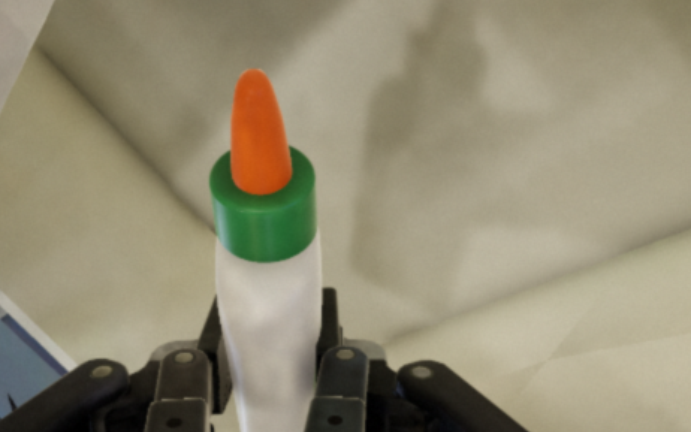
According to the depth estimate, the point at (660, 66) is 188 millimetres from the camera.
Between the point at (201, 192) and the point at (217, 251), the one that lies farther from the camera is the point at (201, 192).
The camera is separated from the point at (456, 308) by 279 millimetres.
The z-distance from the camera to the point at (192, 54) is 260 millimetres.
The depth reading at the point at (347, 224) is 278 millimetres.
